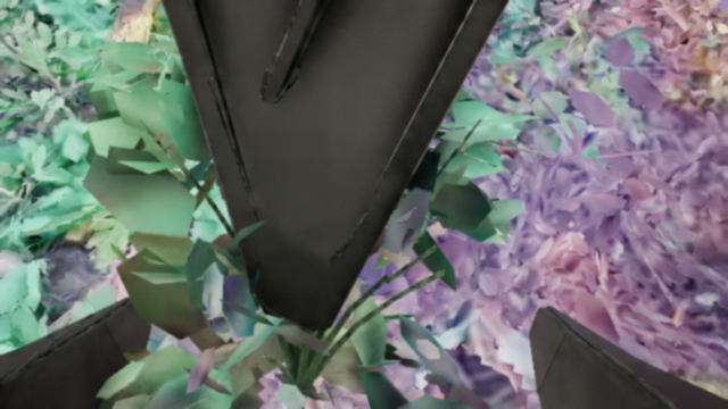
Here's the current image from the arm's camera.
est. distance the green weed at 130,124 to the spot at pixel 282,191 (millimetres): 30
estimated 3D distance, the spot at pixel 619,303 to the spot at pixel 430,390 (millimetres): 109
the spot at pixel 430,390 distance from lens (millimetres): 300
